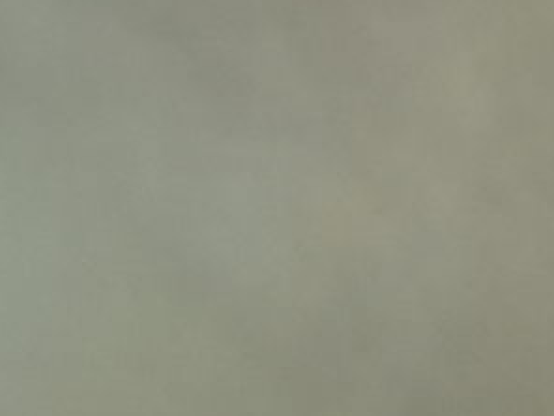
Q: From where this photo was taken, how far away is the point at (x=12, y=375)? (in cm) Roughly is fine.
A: 7 centimeters
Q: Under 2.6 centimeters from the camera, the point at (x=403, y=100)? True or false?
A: false
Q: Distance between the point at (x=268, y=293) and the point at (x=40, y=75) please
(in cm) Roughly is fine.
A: 2 centimeters
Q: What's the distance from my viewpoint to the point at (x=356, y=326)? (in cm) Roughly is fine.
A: 7 centimeters
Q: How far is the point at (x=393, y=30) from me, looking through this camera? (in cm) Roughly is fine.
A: 6 centimeters
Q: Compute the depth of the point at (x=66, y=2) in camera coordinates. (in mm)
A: 61 millimeters
